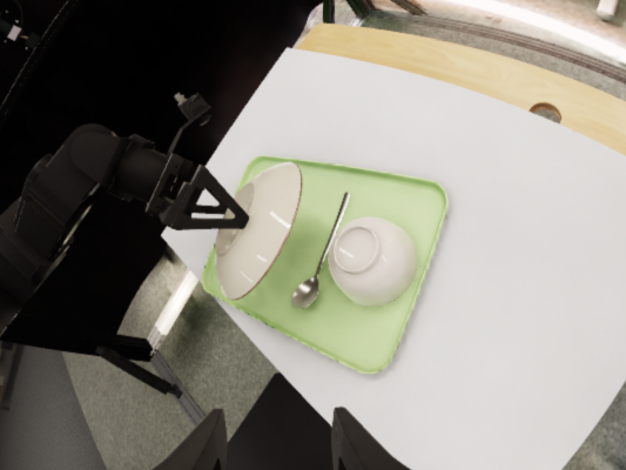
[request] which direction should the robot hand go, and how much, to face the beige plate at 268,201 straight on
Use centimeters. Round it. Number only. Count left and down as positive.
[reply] +1, +0
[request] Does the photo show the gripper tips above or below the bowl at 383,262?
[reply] below
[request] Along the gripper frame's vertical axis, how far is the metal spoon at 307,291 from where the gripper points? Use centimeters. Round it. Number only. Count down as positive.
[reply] +15
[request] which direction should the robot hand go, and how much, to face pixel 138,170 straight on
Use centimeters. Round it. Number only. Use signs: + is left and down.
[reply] +14, -4
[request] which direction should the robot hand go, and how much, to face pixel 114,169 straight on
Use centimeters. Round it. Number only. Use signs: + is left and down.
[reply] +17, -5
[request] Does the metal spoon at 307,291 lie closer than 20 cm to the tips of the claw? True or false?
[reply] false
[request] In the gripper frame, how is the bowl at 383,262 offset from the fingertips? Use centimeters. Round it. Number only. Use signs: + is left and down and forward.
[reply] -12, +7, +31
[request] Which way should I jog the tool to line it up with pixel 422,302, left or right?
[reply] right
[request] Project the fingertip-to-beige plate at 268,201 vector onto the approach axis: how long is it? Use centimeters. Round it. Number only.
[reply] 30
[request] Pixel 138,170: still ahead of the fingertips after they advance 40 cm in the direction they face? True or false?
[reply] false
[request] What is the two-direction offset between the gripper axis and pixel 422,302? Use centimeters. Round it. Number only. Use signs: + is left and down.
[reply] -18, +12
